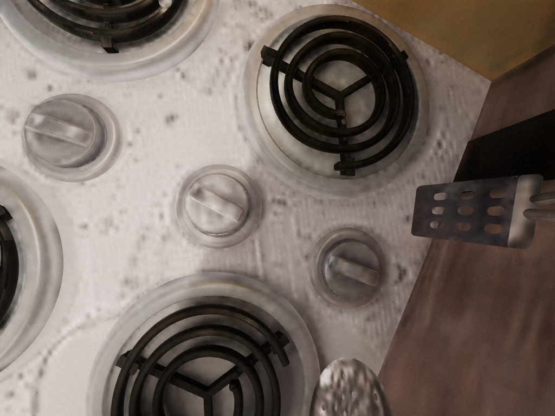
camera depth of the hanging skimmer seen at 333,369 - 13 cm
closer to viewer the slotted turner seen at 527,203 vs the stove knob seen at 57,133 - the slotted turner
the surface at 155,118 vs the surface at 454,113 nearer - the surface at 155,118
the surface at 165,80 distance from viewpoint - 18 cm
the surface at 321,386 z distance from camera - 13 cm
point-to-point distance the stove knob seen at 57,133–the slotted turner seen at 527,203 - 22 cm
